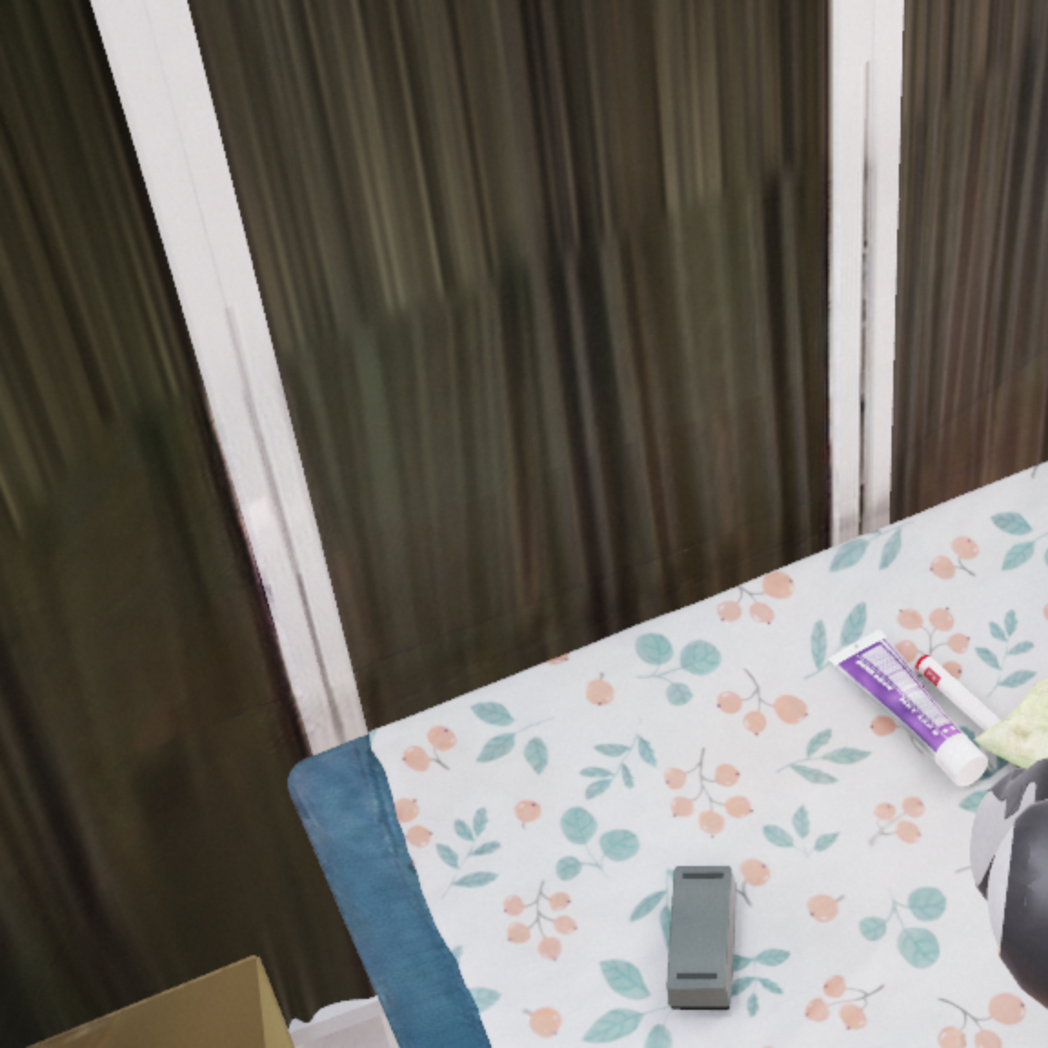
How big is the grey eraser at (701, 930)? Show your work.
True span ≈ 11.4 cm
Edges: (697, 1009), (705, 866)
Span in the image = √((705 − 697)² + (1009 − 866)²) = 143 px
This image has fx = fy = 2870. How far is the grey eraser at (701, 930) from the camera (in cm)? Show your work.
Depth = focal length × true span / span in the image = 2870 × 11.4 / 143 = 228.8 cm
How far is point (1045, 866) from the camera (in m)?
1.480
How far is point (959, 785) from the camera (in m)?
2.319
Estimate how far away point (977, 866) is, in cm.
189.6
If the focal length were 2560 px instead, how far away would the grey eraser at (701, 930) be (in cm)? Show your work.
Depth = focal length × true span / span in the image = 2560 × 11.4 / 143 = 204.1 cm
